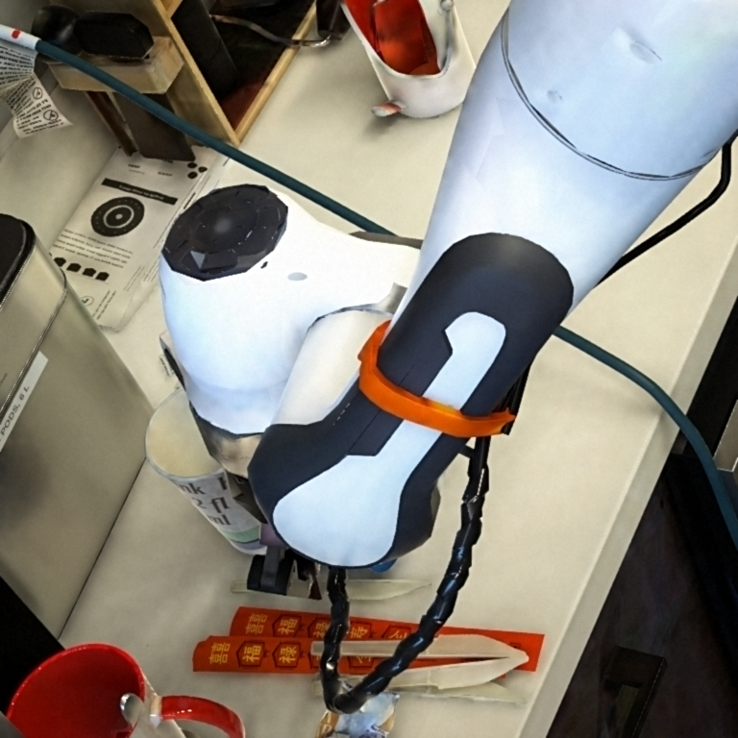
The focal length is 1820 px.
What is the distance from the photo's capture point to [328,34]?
5.338 feet

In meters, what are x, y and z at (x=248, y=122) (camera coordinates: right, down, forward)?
(-0.105, -0.216, 1.595)

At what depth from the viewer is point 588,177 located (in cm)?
76.2

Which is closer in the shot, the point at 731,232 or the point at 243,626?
the point at 243,626

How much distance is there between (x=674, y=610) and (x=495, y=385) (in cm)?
60.4

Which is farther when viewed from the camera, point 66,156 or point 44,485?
point 66,156

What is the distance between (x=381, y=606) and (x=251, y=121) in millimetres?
537

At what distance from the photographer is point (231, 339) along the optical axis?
969 millimetres

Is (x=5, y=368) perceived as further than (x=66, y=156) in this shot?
No

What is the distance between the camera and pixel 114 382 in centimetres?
134.8

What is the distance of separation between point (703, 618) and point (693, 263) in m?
0.30

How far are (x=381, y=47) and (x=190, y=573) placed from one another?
494 millimetres

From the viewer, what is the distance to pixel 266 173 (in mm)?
1338

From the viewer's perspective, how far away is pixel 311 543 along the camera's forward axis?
93.0 cm

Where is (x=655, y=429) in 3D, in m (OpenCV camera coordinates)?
(0.197, 0.041, 1.254)

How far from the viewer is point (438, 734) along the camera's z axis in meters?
1.16

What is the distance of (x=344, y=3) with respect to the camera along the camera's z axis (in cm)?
148.8
